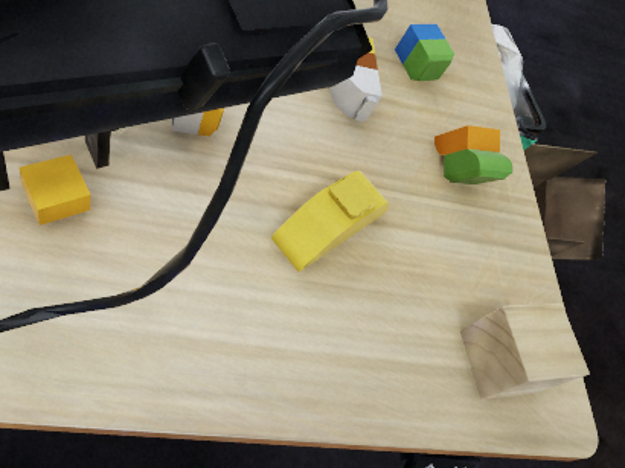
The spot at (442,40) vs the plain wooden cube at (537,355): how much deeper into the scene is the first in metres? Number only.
0.163
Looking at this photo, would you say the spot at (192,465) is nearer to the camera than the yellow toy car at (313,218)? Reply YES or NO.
NO.
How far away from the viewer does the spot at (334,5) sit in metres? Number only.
0.179
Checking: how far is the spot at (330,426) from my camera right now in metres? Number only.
0.350
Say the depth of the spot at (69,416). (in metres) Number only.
0.300
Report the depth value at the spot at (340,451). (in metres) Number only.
1.224
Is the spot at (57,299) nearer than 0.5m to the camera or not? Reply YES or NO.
YES.
